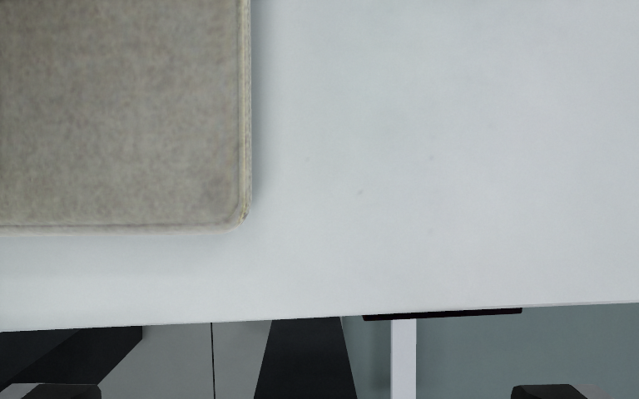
What's the z-distance of pixel (405, 317) from the camera? A rough figure will do.
Pixel (405, 317) sits about 17 inches away.

Range to pixel (431, 142)? A rough figure will do.
15 inches, roughly.

What's the camera's distance to pixel (85, 323)? A rough figure will do.
15 inches or so.

Find the depth of pixel (8, 268). A rough figure will do.
Roughly 15 inches from the viewpoint.

How far from pixel (615, 95) is pixel (431, 142)? A rough figure will do.
About 6 inches, straight-line.

Is pixel (446, 184) nearer to the point the photo was taken from than pixel (221, 391)? Write 1 for yes and 0 for no.
1

Check: pixel (615, 95) nearer than 6 inches to camera? Write 1 for yes and 0 for no.
0

